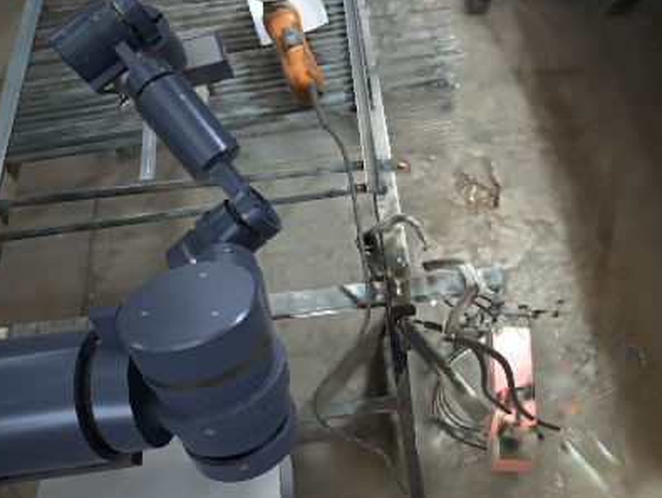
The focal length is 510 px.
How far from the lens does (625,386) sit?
1.449 metres

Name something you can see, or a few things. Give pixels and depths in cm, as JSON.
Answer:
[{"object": "frame bar", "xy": [404, 304], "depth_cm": 75.6}, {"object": "orange angle grinder", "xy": [275, 0], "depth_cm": 104.6}]

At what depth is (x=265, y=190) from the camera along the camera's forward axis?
2031mm

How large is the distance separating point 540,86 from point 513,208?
2.089 feet

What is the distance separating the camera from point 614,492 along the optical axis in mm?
1302

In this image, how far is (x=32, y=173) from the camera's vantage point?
2.225m

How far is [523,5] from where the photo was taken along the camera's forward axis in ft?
7.882

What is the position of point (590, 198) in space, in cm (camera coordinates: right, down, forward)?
(95.8, -18.3, 181.8)

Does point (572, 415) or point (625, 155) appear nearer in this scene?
point (572, 415)

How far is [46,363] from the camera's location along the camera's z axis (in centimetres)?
36.2

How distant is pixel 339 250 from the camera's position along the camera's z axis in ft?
6.053

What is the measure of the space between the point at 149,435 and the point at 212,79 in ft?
2.159

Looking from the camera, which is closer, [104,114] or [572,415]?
[104,114]

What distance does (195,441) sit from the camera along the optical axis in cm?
36.7

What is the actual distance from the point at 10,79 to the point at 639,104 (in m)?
2.088

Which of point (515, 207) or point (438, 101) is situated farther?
point (438, 101)

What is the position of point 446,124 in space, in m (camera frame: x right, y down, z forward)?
(0.475, -0.492, 2.089)

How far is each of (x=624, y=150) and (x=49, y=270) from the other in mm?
2188
